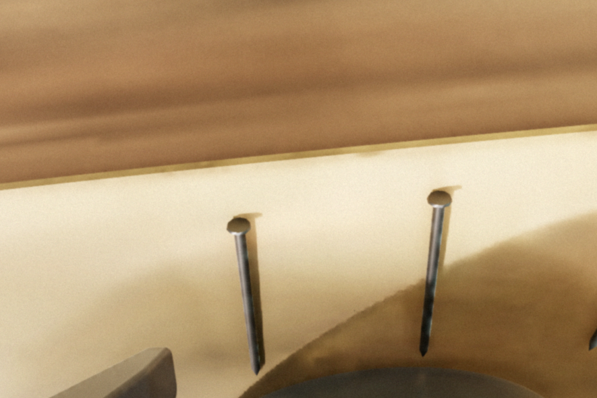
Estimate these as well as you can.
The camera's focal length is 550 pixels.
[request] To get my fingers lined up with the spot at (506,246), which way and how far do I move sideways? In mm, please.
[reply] Right: 40 millimetres
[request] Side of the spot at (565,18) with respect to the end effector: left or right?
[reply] Right
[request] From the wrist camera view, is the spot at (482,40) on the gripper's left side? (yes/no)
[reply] No
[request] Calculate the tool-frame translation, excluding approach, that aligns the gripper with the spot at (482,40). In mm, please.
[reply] Right: 38 millimetres and up: 65 millimetres
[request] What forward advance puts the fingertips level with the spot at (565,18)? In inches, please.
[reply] 4.1 inches
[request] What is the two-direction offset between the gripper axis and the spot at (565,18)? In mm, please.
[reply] Right: 67 millimetres and up: 72 millimetres
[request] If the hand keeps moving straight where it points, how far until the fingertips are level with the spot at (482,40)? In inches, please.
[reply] 3.9 inches
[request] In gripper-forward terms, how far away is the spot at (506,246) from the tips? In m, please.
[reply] 0.059 metres
